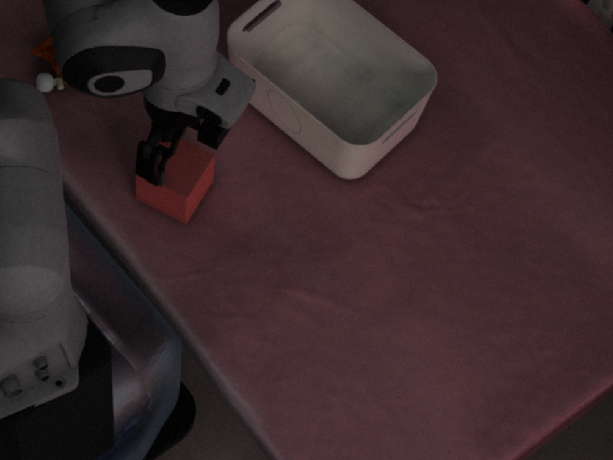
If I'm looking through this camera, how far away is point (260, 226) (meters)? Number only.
2.11

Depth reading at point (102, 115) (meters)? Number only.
2.17

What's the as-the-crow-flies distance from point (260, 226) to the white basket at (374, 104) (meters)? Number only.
0.24

